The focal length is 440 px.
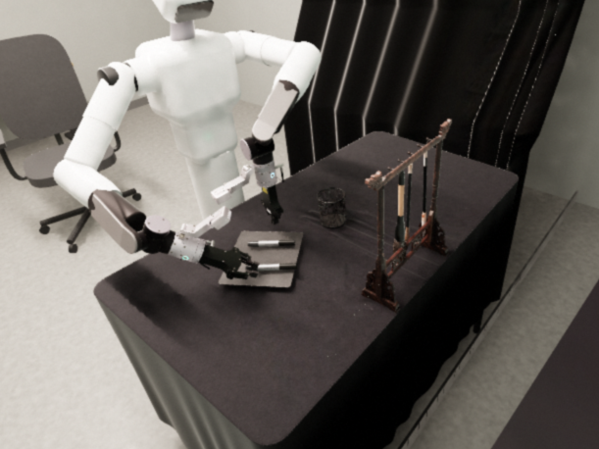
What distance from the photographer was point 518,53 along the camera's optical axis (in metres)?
1.463

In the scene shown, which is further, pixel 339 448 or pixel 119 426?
pixel 119 426

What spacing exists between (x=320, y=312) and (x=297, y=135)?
1527 millimetres

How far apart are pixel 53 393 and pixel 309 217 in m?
1.350

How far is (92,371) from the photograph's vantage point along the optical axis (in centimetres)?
194.9

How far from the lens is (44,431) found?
1.739m

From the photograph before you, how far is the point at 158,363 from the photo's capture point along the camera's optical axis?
1084 millimetres

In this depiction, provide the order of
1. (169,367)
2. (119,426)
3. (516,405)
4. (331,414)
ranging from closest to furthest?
(331,414), (169,367), (516,405), (119,426)

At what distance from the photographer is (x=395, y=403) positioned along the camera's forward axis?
1.266 meters

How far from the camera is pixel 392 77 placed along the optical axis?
6.174ft

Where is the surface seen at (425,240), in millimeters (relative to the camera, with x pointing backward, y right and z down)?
(-1169, 340, 43)

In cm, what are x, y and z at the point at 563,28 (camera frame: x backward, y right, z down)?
(-137.1, 85.2, -63.2)

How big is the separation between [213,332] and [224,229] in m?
0.422

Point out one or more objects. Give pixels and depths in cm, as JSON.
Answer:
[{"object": "dark brown brush rack", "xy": [380, 275], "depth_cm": 101.8}, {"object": "black mesh pen holder", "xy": [329, 222], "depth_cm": 133.1}]

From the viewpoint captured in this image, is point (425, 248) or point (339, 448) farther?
point (425, 248)

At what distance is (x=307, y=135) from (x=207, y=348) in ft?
5.305

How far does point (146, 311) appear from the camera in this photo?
1.147 meters

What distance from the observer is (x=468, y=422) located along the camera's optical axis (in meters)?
1.569
